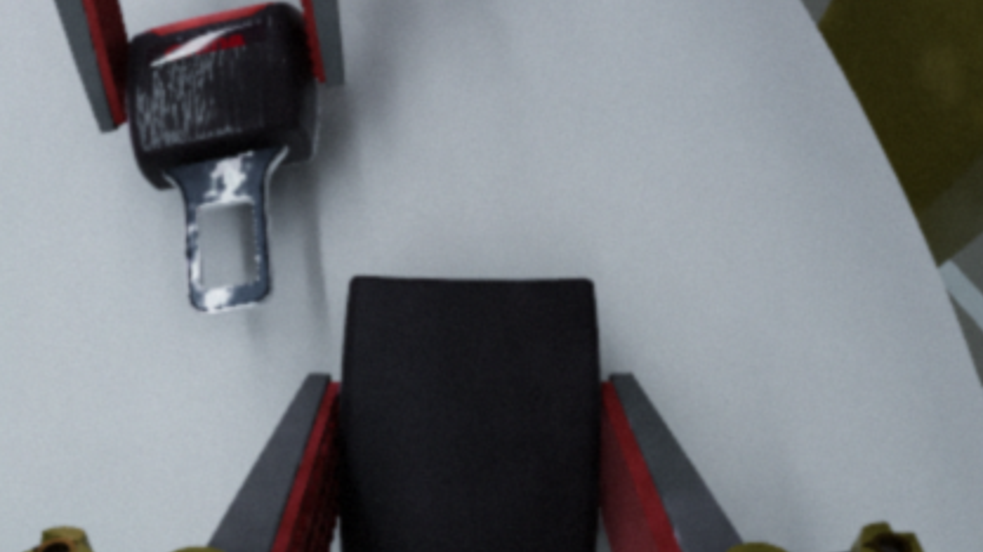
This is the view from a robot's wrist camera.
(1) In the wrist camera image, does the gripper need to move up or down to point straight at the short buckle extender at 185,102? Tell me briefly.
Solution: Looks like up.
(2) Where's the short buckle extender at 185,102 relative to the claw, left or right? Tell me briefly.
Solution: Pretty sure it's left.
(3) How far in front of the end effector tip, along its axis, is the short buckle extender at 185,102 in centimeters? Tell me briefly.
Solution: 4.5 cm from the fingertips.
